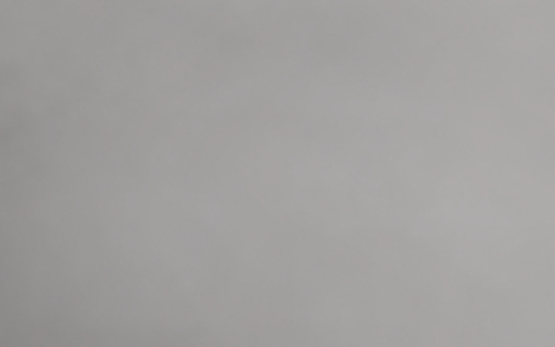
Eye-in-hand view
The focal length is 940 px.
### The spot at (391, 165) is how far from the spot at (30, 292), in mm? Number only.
59

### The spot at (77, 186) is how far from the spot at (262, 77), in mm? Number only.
34

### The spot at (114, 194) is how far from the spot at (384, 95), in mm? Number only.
46

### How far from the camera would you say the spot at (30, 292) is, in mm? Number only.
142

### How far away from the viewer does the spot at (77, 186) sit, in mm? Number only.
147

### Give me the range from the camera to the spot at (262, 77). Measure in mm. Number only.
152

